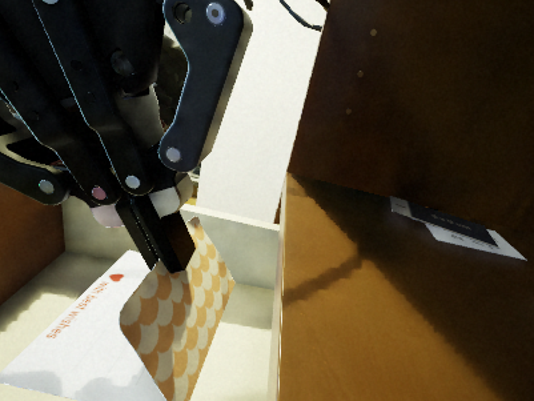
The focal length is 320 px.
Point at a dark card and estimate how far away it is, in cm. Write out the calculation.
Location: (406, 207)
Opposite edges: (390, 202), (492, 237)
Apparent span = √((492 − 390)² + (237 − 202)²) = 108 px
Physical span ≈ 9.8 cm
Distance = focal length × physical span / apparent span = 320 × 9.8 / 108 = 29.0 cm
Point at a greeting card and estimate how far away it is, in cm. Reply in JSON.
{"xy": [131, 333], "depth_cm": 10.8}
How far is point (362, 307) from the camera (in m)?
0.158
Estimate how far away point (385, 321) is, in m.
0.153
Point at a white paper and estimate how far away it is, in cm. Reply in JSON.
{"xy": [508, 248], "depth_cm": 28.7}
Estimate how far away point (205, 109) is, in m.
0.106
